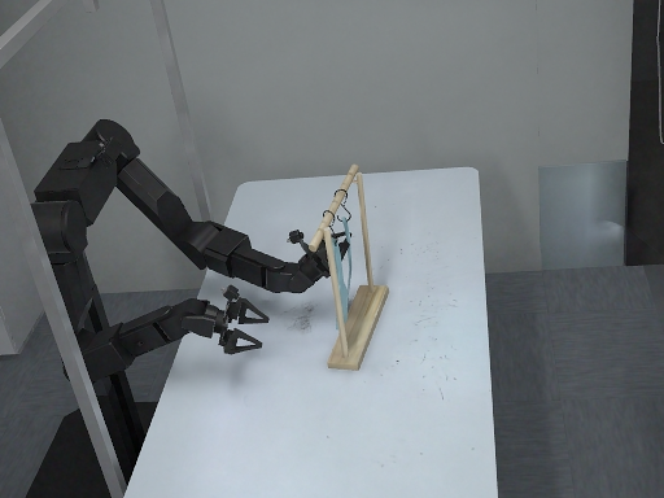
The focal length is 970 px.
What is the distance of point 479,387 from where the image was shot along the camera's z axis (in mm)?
2244

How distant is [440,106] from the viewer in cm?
361.5

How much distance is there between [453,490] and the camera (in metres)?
1.986

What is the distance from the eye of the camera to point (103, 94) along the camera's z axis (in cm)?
372.6

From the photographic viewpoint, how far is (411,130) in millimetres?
3678

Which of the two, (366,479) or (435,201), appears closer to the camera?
(366,479)

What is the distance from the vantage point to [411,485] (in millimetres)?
2014

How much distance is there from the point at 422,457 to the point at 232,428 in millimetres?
452

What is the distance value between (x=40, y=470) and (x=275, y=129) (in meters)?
1.526

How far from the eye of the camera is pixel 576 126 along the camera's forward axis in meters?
3.602

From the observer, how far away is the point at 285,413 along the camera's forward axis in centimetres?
225.6

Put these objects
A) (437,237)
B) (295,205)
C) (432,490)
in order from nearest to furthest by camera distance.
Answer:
(432,490) < (437,237) < (295,205)

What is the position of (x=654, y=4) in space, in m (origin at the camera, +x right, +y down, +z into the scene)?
(1.109, -0.841, 3.329)

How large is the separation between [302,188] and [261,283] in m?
0.747

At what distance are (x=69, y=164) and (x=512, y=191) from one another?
1.936m

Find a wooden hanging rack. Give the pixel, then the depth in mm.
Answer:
(355, 349), 2393 mm

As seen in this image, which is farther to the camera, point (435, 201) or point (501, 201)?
point (501, 201)

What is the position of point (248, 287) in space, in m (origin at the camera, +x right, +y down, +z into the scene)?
(-0.236, 0.108, 2.725)
